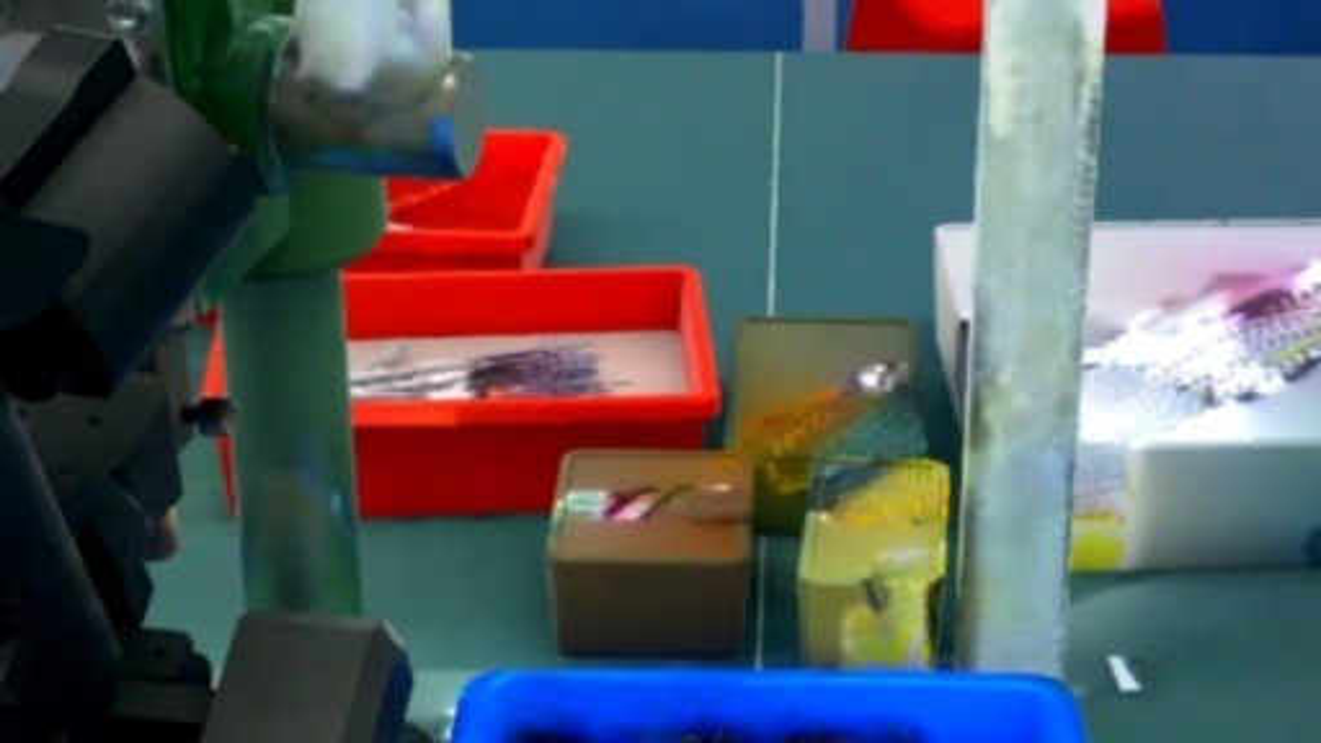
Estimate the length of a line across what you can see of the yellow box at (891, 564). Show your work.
True span ~ 5.2 cm
Edges: (800, 561), (943, 567)
Span in pixels = sqrt((943 - 800)**2 + (567 - 561)**2) = 143 px
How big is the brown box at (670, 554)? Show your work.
True span ~ 7.6 cm
Edges: (545, 551), (750, 556)
Span in pixels = sqrt((750 - 545)**2 + (556 - 551)**2) = 205 px
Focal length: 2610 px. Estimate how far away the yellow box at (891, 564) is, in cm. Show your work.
Depth = focal length * true span / span in pixels = 2610 * 5.2 / 143 = 94.9 cm
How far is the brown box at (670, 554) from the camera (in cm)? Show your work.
Depth = focal length * true span / span in pixels = 2610 * 7.6 / 205 = 96.8 cm
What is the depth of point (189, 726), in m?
0.62
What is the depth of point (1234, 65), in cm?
160.8
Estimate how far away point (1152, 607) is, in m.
1.02
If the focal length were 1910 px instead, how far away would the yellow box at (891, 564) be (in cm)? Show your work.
Depth = focal length * true span / span in pixels = 1910 * 5.2 / 143 = 69.5 cm
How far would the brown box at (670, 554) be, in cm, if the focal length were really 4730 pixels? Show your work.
Depth = focal length * true span / span in pixels = 4730 * 7.6 / 205 = 175.4 cm
